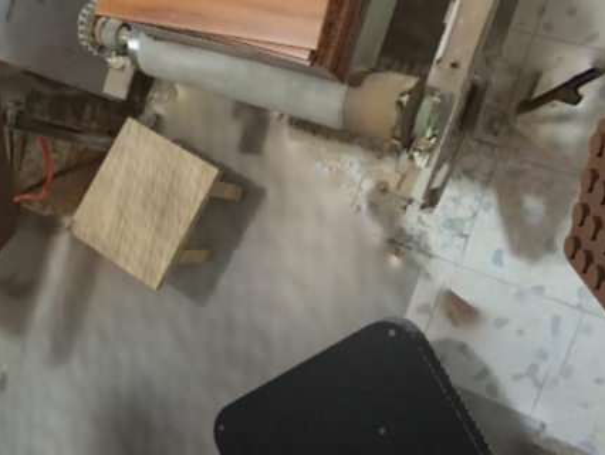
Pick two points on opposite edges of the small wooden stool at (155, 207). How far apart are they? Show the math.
Real size ≈ 33.4 cm
Endpoints: (121, 267), (189, 150)
Size in pixels = √((189 - 121)² + (267 - 150)²) = 135 px
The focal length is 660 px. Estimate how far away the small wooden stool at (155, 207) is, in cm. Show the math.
Depth = focal length × real size / size in pixels = 660 × 33.4 / 135 = 163.3 cm
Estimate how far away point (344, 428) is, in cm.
130.6
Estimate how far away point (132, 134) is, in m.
1.631
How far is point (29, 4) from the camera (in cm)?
141.3
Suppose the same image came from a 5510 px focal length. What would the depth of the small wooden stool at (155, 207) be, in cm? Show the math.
Depth = focal length × real size / size in pixels = 5510 × 33.4 / 135 = 1363.2 cm
